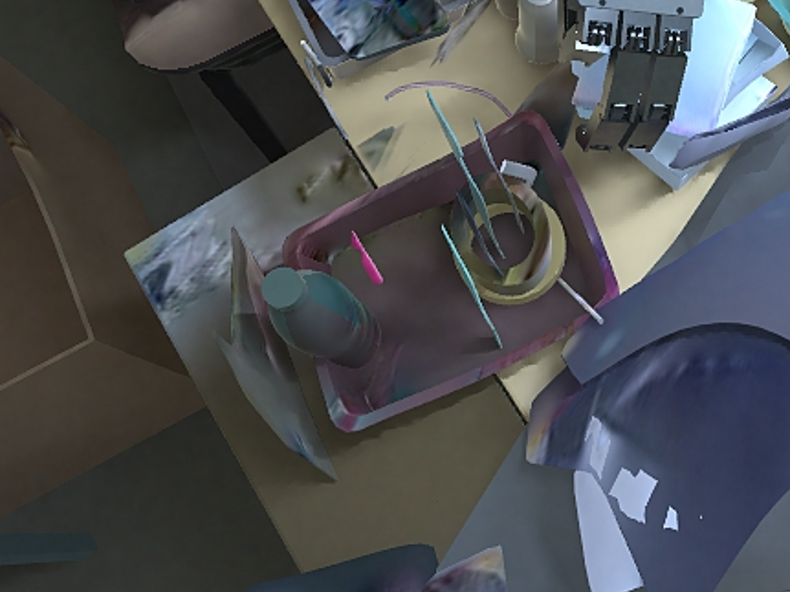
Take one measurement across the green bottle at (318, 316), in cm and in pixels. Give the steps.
True size ≈ 6.4 cm
Opposite edges: (302, 351), (337, 280)
Size in pixels = √((337 - 302)² + (351 - 280)²) = 79 px
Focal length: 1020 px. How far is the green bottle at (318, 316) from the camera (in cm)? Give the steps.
Distance = focal length · true size / size in pixels = 1020 · 6.4 / 79 = 82.6 cm
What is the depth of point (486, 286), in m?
0.908
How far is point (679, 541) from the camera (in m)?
0.768
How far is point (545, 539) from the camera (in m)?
0.892
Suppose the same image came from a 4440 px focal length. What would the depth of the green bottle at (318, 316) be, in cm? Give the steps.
Distance = focal length · true size / size in pixels = 4440 · 6.4 / 79 = 359.7 cm
